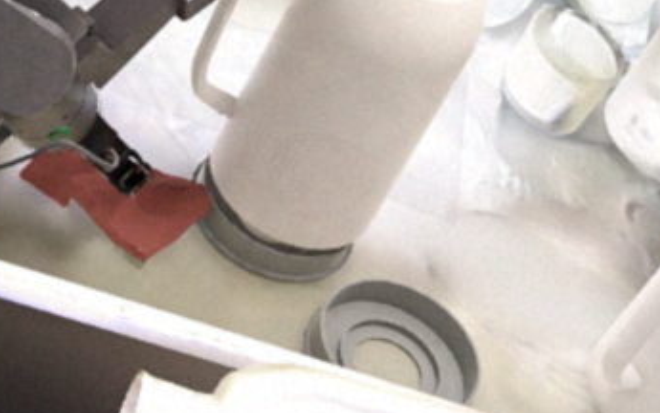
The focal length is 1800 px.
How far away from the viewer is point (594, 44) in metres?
1.588

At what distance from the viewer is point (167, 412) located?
3.417 feet

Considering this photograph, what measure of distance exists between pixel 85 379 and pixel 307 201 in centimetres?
22.2

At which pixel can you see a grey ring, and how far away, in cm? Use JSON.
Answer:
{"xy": [375, 303], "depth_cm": 133.6}

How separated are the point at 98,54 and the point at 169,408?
0.713ft

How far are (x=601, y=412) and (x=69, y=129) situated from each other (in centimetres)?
48.7

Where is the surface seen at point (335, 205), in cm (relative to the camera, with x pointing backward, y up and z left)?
(-126.5, 0.1, -0.4)

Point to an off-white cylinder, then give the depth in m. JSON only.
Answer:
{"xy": [563, 52], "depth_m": 1.604}

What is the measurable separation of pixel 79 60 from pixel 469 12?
10.48 inches

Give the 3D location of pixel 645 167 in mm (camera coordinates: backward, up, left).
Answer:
(-1585, 35, -278)

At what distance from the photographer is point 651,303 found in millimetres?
1244

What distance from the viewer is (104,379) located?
112.3cm

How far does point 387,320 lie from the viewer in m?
1.319

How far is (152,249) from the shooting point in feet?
4.168

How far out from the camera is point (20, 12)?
96.0 cm

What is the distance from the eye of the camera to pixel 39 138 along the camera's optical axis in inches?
43.02
